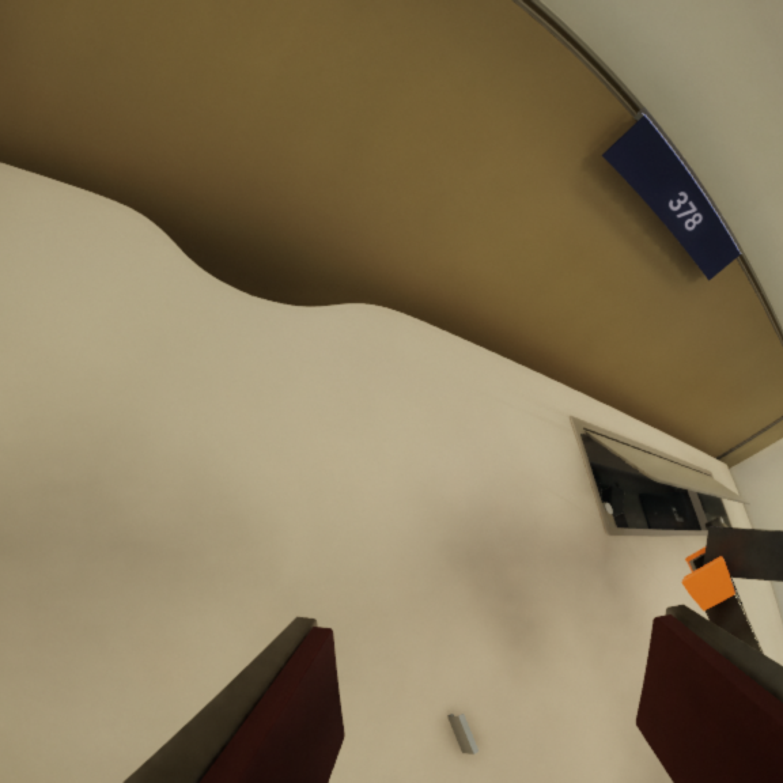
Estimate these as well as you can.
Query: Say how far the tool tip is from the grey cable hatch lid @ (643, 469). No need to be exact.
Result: 16 in
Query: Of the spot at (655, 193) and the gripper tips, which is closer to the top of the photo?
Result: the spot at (655, 193)
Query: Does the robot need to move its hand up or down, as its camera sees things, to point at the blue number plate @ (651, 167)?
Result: up
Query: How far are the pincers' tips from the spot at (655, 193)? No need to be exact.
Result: 15 in
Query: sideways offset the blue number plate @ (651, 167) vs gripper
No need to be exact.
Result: right 6 in
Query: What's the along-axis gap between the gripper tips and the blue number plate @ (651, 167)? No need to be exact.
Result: 9 in
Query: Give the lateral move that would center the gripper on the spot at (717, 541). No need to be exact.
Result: right 5 in
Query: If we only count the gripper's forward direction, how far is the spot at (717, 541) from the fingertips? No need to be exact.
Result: 5 in
